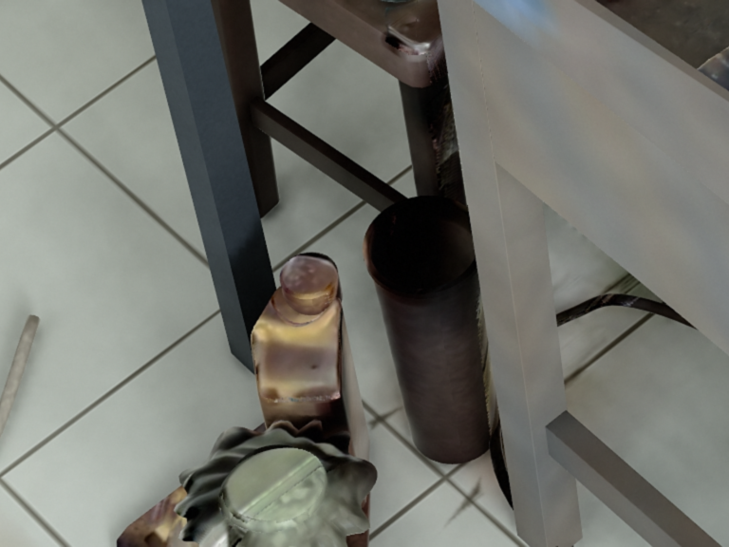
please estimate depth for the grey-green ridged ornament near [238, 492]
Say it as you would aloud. two hundred eighty-nine centimetres
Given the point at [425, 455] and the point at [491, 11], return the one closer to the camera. the point at [491, 11]
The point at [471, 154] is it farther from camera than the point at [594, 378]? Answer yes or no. no
